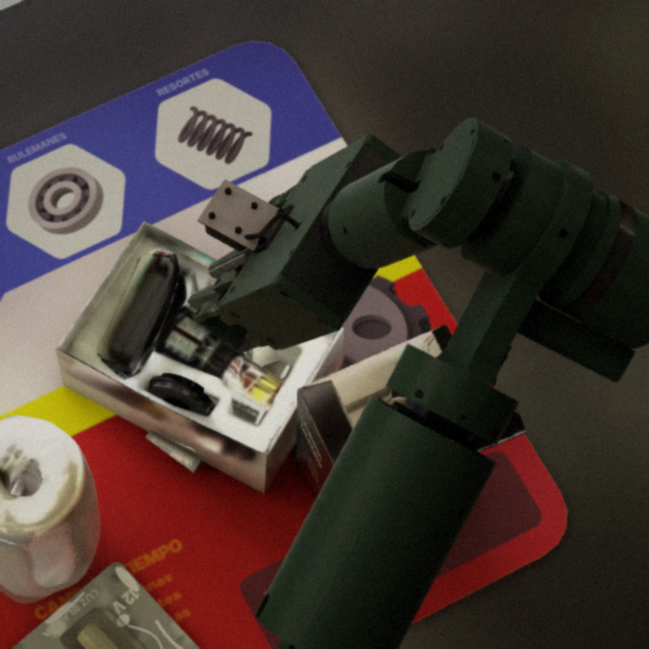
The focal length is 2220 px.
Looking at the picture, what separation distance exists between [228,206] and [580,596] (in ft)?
1.062

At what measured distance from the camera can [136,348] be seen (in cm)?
129.0

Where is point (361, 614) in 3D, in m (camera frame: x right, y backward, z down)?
(0.016, -0.941, 0.123)

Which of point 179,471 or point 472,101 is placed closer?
point 179,471

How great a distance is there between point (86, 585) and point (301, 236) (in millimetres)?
307

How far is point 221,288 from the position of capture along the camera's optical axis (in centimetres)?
120.2

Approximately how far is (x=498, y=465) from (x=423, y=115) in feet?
0.797

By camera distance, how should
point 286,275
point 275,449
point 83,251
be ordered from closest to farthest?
point 286,275 < point 275,449 < point 83,251

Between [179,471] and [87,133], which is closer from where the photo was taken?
[179,471]

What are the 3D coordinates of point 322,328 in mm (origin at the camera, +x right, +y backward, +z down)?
(-1, -1079, 2)

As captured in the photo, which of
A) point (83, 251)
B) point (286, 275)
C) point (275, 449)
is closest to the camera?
point (286, 275)

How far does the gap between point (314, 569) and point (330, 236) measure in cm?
18.6

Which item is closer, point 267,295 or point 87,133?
point 267,295

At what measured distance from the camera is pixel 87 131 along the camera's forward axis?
1404mm

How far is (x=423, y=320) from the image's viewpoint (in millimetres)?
1353

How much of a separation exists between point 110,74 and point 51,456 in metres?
0.331

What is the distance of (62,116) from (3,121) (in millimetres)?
37

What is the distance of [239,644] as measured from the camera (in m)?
1.267

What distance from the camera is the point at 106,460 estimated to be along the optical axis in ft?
4.303

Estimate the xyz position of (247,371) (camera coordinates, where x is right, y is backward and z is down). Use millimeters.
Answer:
(-45, -1299, 28)

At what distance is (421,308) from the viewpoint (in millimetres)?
1357

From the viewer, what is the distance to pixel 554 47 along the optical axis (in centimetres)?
143.9

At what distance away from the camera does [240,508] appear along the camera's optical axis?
1.301 meters
